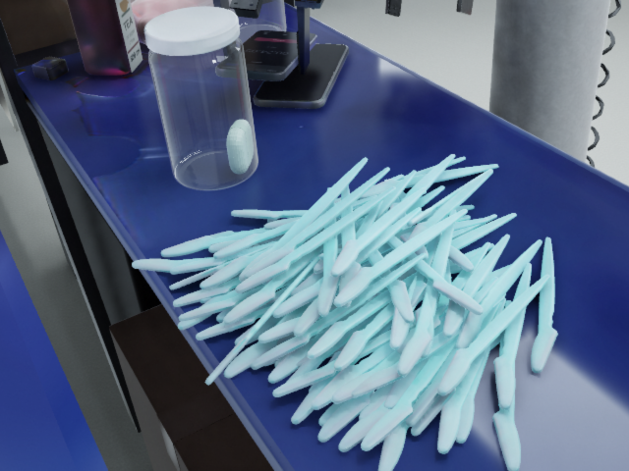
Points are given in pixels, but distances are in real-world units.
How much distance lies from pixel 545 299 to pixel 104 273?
36.24 inches

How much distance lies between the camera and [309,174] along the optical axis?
732 mm

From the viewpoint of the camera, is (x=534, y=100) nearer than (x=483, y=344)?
No

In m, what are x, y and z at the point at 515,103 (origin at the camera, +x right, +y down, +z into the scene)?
(0.300, -0.197, 1.148)

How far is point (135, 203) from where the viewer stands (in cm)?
71.2

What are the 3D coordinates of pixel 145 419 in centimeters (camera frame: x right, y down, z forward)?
(-22.5, 24.6, 103.0)

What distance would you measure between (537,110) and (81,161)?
67.6 centimetres

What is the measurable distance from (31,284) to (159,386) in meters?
1.03

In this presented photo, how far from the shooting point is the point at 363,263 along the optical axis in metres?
0.61

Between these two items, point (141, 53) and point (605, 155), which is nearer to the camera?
point (141, 53)

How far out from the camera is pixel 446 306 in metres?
0.55

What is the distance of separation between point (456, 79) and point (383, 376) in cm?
220.0

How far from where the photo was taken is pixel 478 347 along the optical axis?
0.51m

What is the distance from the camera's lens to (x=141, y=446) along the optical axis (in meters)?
1.42

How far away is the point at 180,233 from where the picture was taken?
668mm

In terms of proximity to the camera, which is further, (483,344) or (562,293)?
(562,293)

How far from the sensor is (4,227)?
6.703 feet
